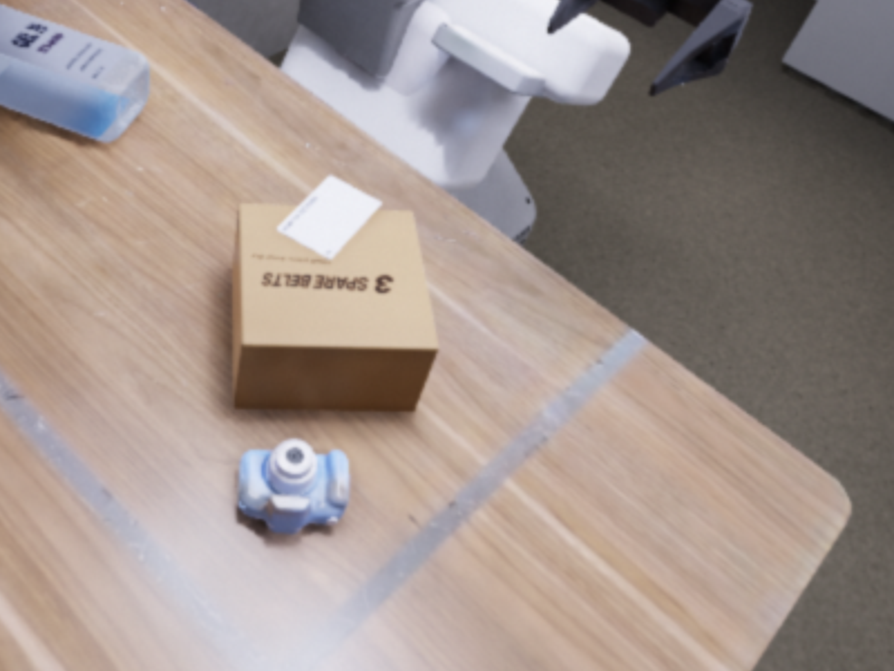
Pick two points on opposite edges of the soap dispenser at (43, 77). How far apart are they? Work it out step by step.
Physical span ≈ 9.7 cm
Opposite edges: (29, 116), (62, 25)
Span in the image = √((62 − 29)² + (116 − 25)²) = 97 px
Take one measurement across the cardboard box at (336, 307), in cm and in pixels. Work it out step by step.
Physical span ≈ 15.7 cm
Opposite edges: (232, 307), (430, 307)
Span in the image = 430 − 232 = 198 px
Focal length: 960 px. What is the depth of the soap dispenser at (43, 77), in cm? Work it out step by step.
Depth = focal length × physical span / span in the image = 960 × 9.7 / 97 = 96.0 cm
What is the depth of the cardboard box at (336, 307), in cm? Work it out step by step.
Depth = focal length × physical span / span in the image = 960 × 15.7 / 198 = 76.1 cm
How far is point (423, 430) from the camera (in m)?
0.786
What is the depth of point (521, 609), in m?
0.694
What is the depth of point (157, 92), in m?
1.029
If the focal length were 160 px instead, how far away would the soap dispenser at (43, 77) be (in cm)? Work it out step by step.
Depth = focal length × physical span / span in the image = 160 × 9.7 / 97 = 16.0 cm
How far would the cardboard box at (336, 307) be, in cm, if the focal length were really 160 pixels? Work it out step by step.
Depth = focal length × physical span / span in the image = 160 × 15.7 / 198 = 12.7 cm
